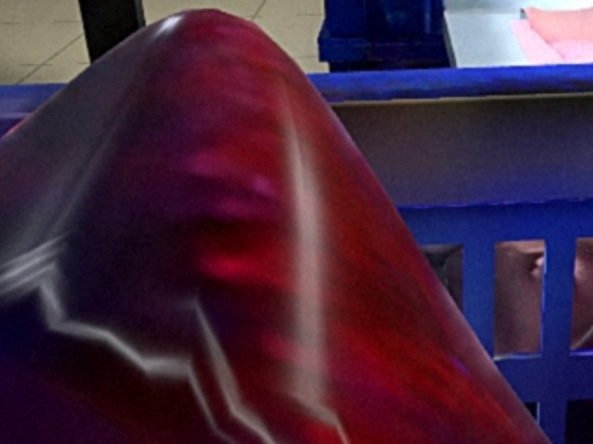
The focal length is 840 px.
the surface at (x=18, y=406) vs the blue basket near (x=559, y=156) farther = the blue basket near (x=559, y=156)
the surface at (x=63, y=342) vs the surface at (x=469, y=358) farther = the surface at (x=469, y=358)
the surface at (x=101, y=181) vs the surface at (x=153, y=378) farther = the surface at (x=101, y=181)
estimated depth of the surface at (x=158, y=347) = 7 cm
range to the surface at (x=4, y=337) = 7 cm
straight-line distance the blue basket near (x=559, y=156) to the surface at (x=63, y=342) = 14 cm
